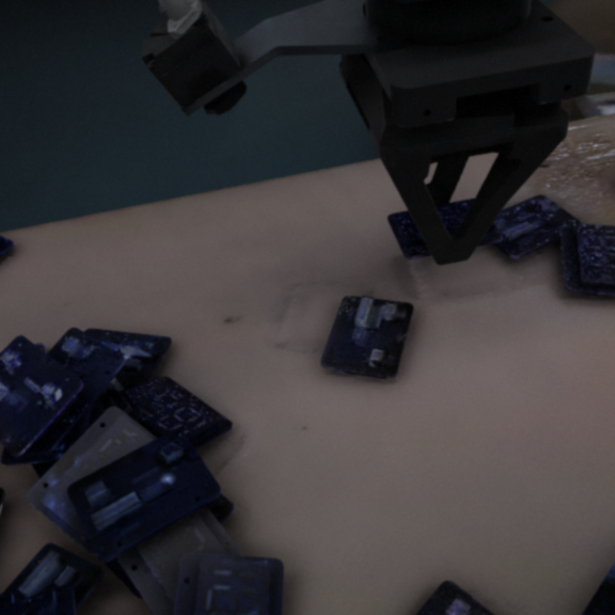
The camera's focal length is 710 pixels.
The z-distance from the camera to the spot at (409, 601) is 23cm.
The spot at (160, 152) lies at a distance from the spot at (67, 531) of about 173cm.
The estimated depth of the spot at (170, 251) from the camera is 37cm.
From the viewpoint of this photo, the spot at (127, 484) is 24cm away.
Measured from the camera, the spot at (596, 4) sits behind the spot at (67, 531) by 122cm.
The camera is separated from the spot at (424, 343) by 31cm.
